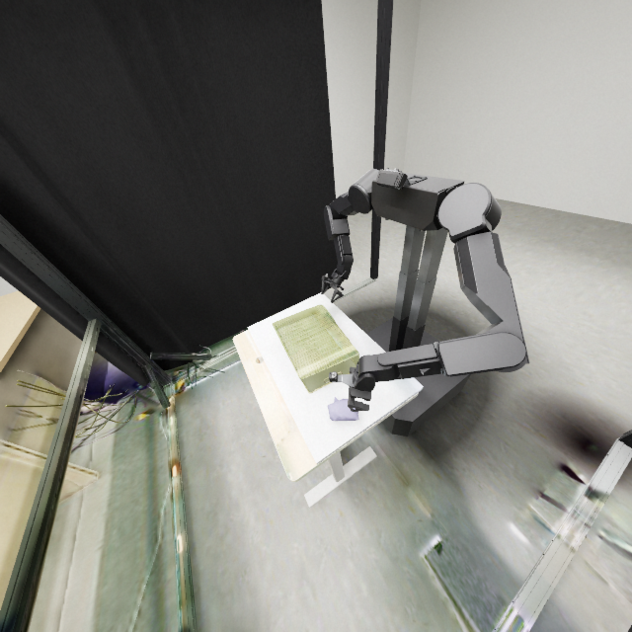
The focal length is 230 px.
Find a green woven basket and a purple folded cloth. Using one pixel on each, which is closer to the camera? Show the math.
Green woven basket: at (317, 351), depth ~ 96.7 cm
Purple folded cloth: at (343, 412), depth ~ 82.8 cm
Compare the depths: 82.8 < 96.7
Closer to the camera: purple folded cloth
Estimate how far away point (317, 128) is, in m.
1.568
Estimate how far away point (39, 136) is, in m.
1.027
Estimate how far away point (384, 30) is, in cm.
129.6
